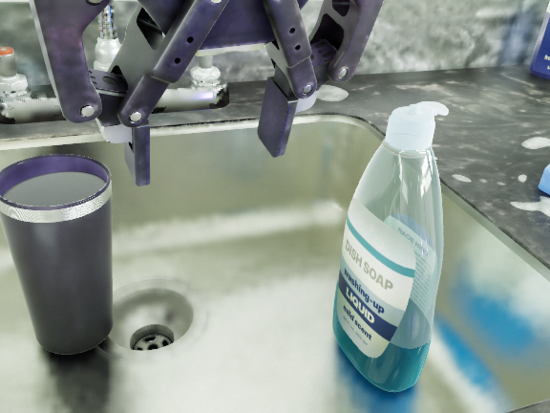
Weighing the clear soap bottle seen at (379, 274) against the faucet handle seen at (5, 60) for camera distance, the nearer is the clear soap bottle.
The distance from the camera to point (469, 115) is 602mm.
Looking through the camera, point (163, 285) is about 544mm away.
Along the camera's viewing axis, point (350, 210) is 407mm out.
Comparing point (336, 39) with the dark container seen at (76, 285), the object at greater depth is the dark container seen at (76, 285).
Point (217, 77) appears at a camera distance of 573mm.
